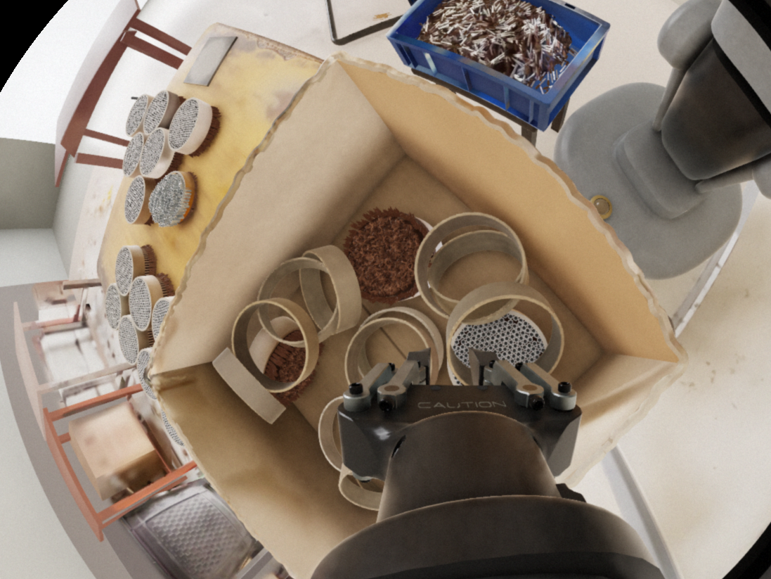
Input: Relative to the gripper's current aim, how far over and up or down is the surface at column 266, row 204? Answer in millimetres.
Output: left 146, up 113
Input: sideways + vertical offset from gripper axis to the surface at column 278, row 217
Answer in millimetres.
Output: left 146, up 105
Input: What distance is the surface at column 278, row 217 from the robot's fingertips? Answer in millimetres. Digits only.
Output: 186
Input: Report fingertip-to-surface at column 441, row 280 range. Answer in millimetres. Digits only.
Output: 127
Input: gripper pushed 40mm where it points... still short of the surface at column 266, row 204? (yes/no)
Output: no
